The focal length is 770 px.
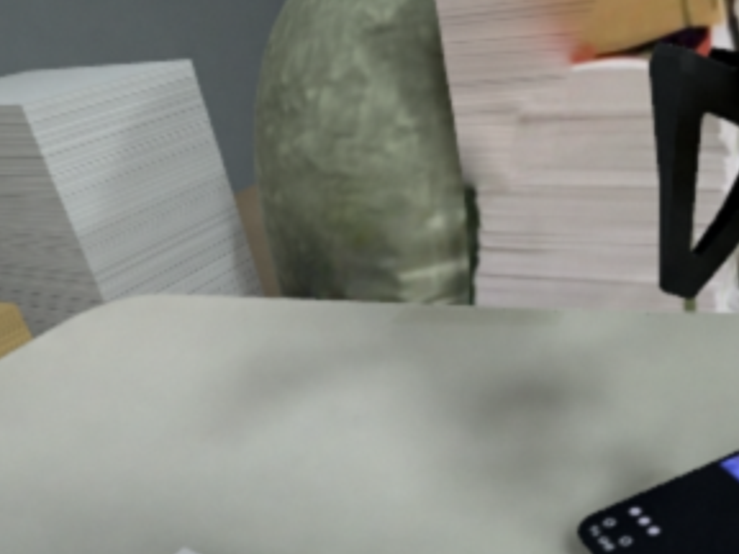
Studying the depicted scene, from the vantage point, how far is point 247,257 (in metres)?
1.743

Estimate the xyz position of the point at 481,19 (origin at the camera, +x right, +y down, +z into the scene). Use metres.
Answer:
(0.151, -0.333, 1.021)

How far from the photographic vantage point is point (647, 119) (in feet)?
3.126

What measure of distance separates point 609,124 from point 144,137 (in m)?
0.896

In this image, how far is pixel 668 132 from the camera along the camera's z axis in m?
0.234

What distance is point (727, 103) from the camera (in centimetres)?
23.1

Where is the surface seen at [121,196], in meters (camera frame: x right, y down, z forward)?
(-0.423, -0.138, 1.501)

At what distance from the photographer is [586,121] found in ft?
3.266

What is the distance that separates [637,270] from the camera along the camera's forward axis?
39.27 inches

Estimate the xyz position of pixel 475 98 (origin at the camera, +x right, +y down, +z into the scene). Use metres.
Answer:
(0.151, -0.243, 1.072)

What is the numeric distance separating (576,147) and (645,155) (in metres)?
0.093

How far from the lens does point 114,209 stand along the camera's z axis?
149.1cm

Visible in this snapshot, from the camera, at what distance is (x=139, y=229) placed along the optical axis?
153.3cm

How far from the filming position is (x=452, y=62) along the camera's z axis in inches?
42.05
